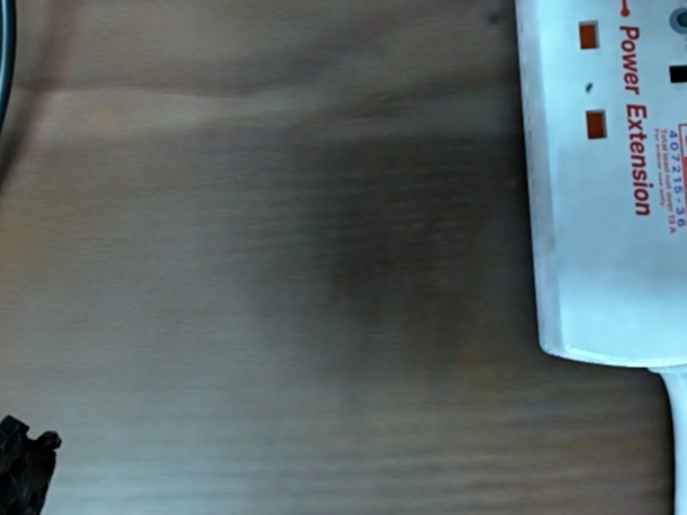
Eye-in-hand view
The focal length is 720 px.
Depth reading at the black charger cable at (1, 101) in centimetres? 19.0 cm.
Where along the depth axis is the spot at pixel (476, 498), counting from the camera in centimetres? 18.9 cm.
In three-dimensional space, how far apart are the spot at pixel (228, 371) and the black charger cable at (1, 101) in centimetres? 9.3 cm.
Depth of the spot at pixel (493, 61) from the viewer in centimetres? 20.1 cm.
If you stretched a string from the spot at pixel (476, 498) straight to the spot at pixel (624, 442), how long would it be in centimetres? 4.2 cm.
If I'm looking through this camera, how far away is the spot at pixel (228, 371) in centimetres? 19.6 cm.
